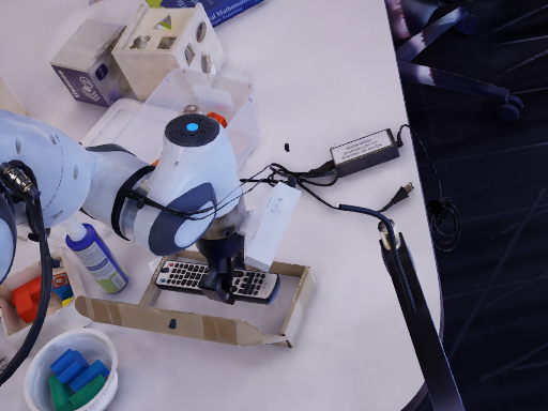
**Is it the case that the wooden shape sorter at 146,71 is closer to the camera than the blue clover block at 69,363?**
nope

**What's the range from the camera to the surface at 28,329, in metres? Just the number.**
1.48

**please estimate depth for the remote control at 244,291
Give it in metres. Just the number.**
1.38

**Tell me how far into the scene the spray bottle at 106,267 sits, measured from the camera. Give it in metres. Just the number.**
1.50

